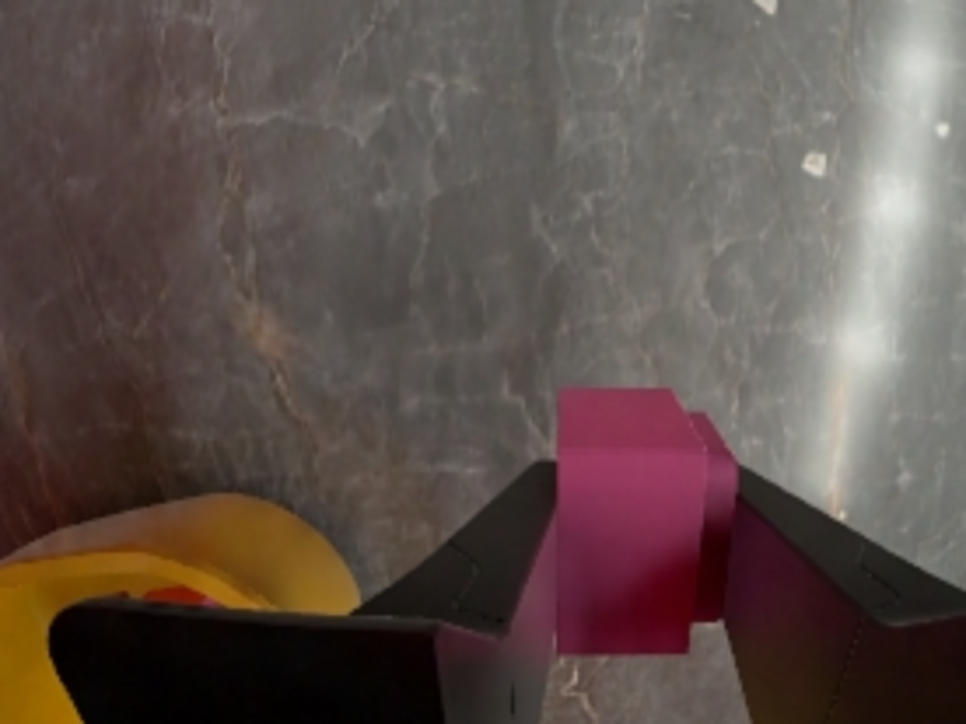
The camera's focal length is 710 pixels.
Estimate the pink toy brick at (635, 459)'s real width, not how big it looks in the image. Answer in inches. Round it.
About 1 in across.

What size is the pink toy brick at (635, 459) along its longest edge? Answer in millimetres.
42 mm or so.

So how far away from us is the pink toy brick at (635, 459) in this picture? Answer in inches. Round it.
It's 3 in away.

